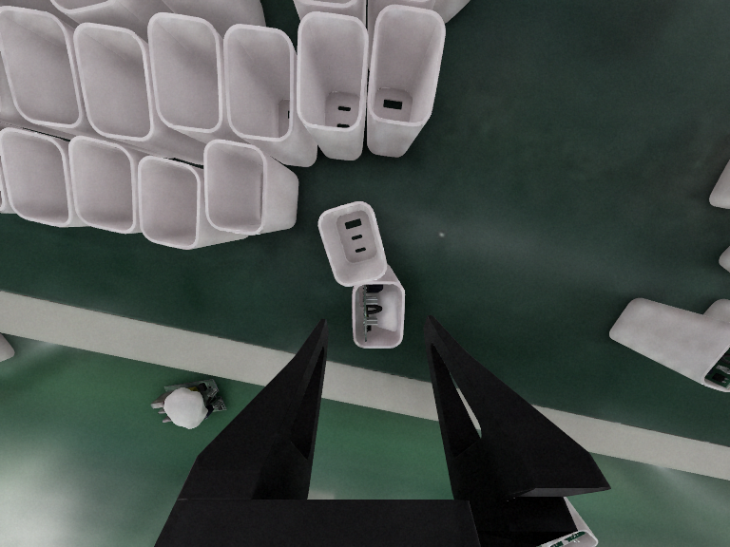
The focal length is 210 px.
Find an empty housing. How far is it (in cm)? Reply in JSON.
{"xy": [201, 69], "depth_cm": 11.4}
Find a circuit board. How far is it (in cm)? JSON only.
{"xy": [375, 311], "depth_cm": 12.8}
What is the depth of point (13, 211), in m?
0.110
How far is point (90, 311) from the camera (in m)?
0.179
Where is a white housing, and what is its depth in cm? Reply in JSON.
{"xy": [367, 269], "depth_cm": 13.8}
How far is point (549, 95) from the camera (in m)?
0.140
